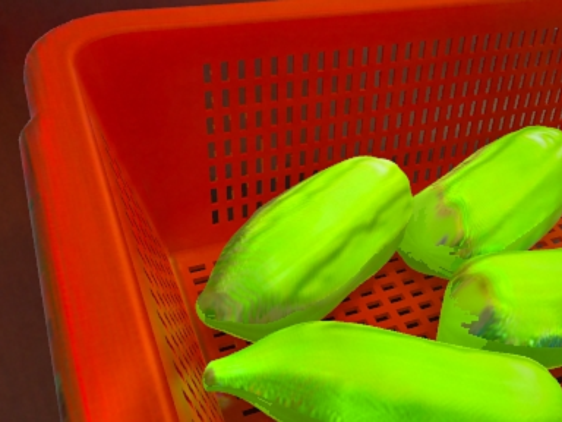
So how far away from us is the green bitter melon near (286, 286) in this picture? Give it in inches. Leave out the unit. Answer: 8.3
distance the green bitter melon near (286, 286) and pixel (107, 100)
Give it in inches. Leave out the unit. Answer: 3.8
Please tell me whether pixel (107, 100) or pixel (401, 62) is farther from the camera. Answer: pixel (401, 62)
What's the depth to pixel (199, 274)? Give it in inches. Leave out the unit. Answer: 10.2
